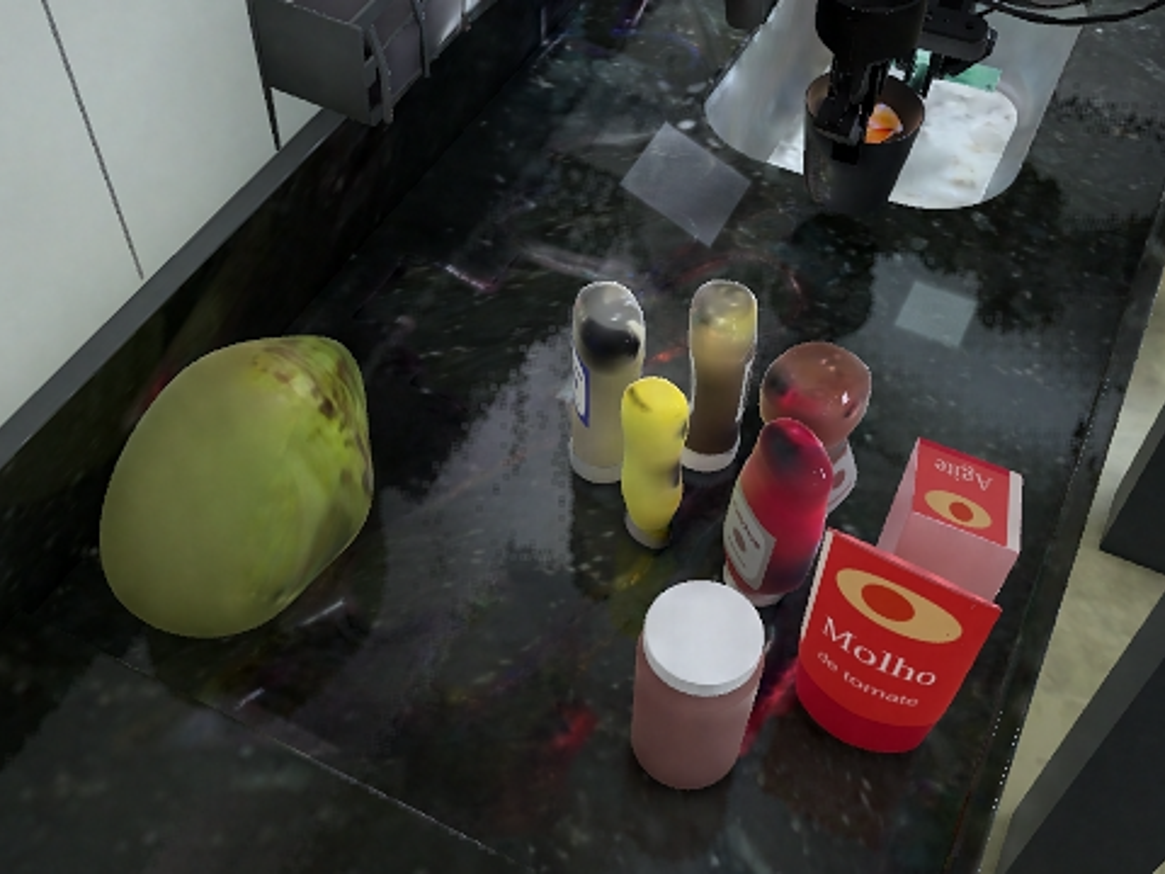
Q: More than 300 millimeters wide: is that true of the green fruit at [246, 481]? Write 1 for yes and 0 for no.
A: 0
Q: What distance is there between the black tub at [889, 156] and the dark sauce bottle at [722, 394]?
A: roughly 285 millimeters
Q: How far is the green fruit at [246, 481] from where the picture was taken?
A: roughly 789 millimeters
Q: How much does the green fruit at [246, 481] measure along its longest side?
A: roughly 222 millimeters
